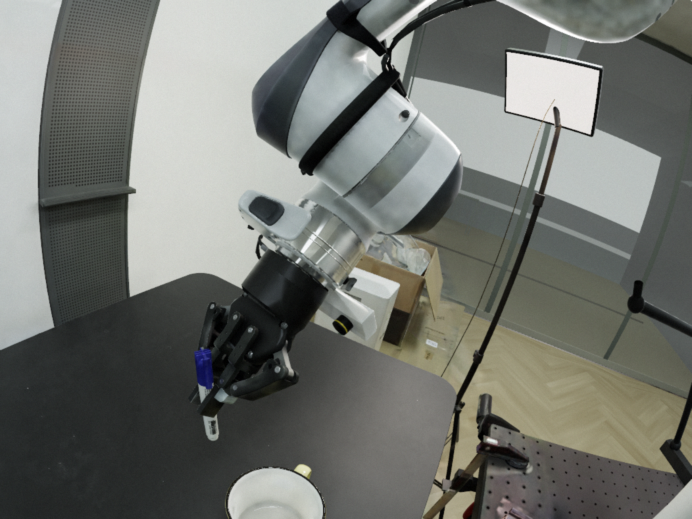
- pixel [434, 375] depth (from camera): 66.7 centimeters
- pixel [376, 316] depth (from camera): 159.7 centimeters
- greater camera distance (pixel [315, 124], pixel [267, 336]): pixel [267, 336]
- pixel [65, 305] camera depth: 83.5 centimeters
- measured depth of pixel [317, 53]: 20.4 centimeters
- pixel [648, 507] range from camera: 33.3 centimeters
- pixel [434, 375] ↔ pixel [648, 507] distance: 53.7 centimeters
